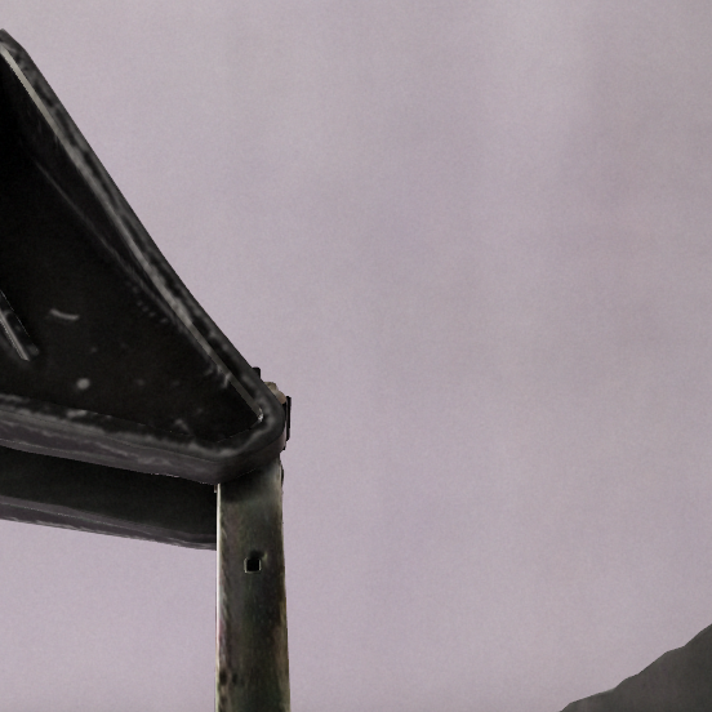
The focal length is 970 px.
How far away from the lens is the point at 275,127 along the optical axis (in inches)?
25.95

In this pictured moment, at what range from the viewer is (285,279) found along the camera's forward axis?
27.13 inches

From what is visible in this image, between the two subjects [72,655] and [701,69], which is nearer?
[701,69]

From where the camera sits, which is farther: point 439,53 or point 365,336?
point 365,336

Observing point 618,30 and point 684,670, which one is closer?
point 684,670

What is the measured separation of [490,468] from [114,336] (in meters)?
0.629

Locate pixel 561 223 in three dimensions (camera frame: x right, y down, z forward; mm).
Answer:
(145, -94, 698)

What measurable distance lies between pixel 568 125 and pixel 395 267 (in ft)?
0.505

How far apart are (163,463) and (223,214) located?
1.848 ft

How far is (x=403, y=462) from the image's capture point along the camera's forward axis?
73.6 centimetres

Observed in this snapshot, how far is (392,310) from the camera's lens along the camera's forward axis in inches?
27.68

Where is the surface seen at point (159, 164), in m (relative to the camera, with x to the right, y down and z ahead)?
(-0.137, -0.134, 0.658)

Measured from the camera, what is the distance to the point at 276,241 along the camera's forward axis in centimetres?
68.1

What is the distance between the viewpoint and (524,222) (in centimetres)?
69.5

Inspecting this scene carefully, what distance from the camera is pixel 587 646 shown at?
2.604 ft

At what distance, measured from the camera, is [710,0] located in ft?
2.185

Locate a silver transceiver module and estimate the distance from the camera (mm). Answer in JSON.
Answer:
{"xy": [258, 603], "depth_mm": 116}

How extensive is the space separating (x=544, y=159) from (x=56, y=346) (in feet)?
1.947
